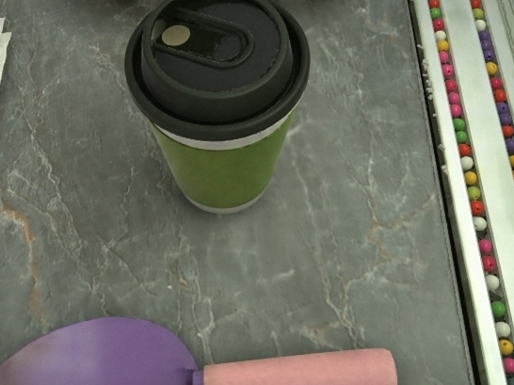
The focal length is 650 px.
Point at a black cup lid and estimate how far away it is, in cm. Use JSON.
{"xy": [221, 68], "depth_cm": 30.3}
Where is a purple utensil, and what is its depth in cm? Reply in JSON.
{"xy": [92, 381], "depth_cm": 35.7}
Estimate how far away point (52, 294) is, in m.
0.393
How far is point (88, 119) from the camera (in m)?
0.451
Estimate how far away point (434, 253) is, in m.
0.387
